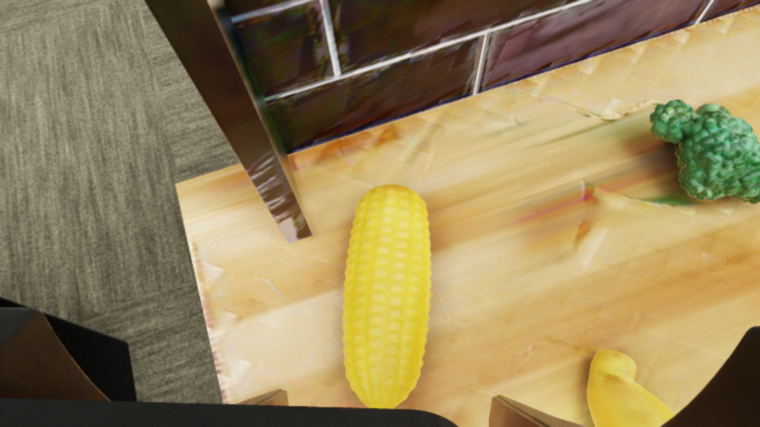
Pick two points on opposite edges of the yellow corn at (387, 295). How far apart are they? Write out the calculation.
Physical size ≈ 3.5 cm
Endpoints: (343, 292), (429, 299)
Size in the image = √((429 - 343)² + (299 - 292)²) = 86 px
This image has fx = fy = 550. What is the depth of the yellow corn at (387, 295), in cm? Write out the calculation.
Distance from the camera = focal length × physical size / size in the image = 550 × 3.5 / 86 = 22.4 cm
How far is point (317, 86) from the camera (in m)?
0.233
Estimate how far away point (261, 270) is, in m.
0.251
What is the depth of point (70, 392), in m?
0.058
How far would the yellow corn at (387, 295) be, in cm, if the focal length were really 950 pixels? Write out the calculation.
Distance from the camera = focal length × physical size / size in the image = 950 × 3.5 / 86 = 38.7 cm
